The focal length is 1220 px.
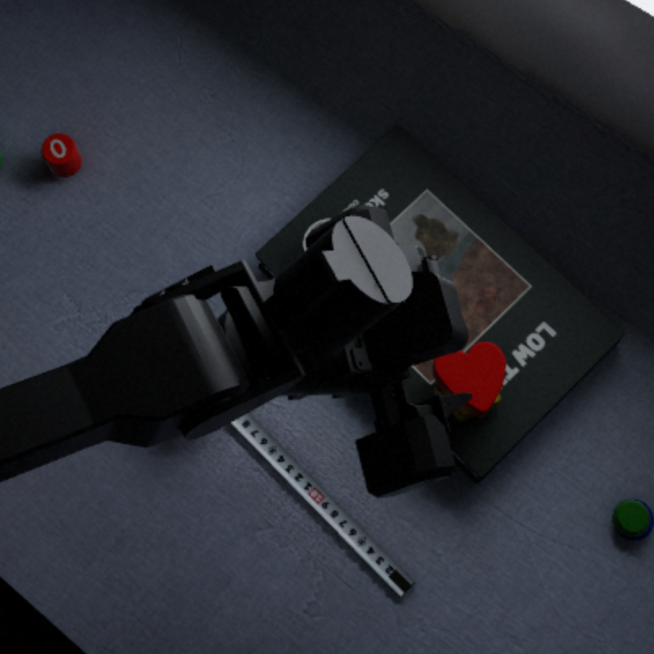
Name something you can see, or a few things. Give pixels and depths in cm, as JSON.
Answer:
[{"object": "green toy", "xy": [638, 518], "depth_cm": 93.1}, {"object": "red cylinder", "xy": [64, 156], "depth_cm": 100.1}, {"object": "tape measure", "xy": [283, 461], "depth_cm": 95.9}]

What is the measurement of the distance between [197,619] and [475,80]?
19.75 inches

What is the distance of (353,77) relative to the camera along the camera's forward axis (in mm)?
1049

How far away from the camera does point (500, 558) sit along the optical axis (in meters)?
0.94

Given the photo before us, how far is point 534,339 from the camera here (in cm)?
95.1

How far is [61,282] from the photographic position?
1003mm

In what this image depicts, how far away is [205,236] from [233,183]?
52 mm

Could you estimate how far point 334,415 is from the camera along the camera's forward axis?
0.97 metres

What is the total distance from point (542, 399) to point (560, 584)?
14.1 cm

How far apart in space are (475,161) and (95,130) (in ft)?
1.06

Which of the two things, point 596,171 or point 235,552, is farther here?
point 596,171

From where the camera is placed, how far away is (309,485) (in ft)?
3.13

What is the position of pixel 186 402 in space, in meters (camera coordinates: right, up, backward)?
(-0.074, -0.040, -0.647)

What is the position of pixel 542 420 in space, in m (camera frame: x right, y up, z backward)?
(0.170, -0.074, -0.968)

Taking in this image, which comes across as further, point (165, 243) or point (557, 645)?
point (165, 243)

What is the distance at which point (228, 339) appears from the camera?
2.334 ft

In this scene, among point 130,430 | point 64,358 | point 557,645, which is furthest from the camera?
point 64,358

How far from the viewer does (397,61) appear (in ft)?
3.45
